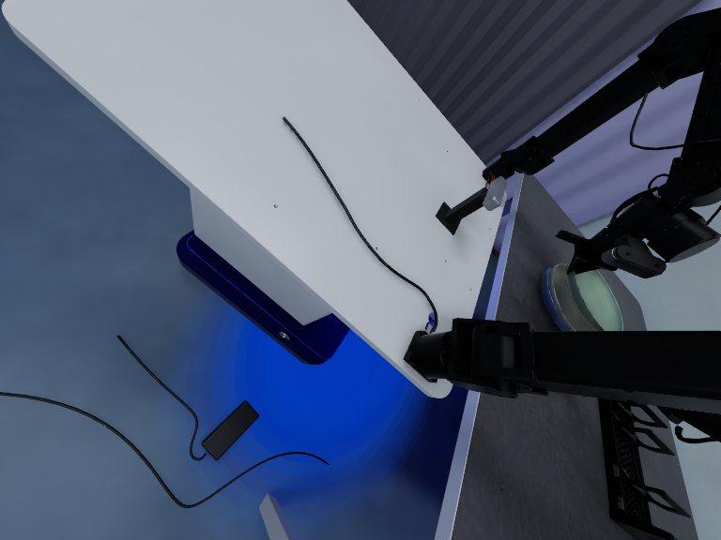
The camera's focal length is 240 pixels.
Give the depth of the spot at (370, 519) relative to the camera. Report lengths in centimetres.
94 cm
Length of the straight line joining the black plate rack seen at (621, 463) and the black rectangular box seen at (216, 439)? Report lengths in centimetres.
106 cm
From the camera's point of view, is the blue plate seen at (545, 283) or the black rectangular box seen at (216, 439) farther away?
the black rectangular box
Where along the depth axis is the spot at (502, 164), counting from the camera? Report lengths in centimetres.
66 cm
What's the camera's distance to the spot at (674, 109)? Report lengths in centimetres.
114 cm
